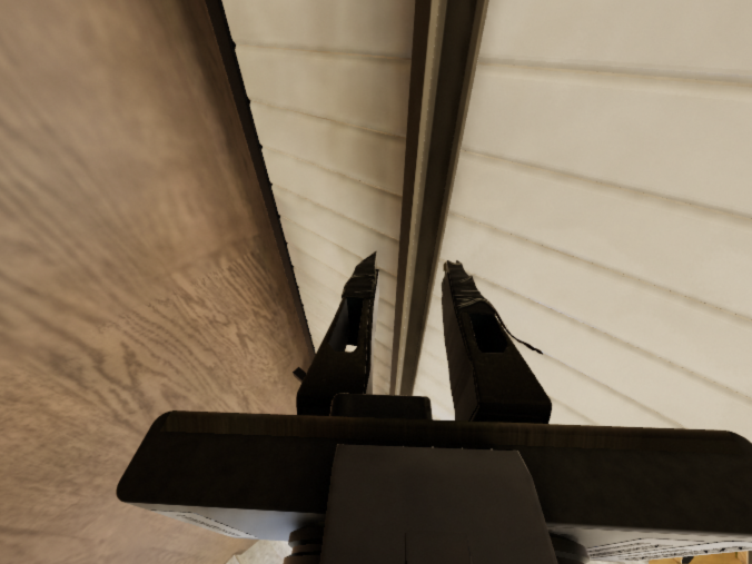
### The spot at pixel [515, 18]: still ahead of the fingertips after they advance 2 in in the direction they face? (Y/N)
N

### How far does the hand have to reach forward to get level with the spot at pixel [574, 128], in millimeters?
The spot at pixel [574, 128] is 6 mm ahead.

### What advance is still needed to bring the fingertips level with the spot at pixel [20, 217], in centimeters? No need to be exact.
Roughly 9 cm.

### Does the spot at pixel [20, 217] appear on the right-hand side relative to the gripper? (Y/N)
N

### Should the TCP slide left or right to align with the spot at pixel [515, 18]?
Right!

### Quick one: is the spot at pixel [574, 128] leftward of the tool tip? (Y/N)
N

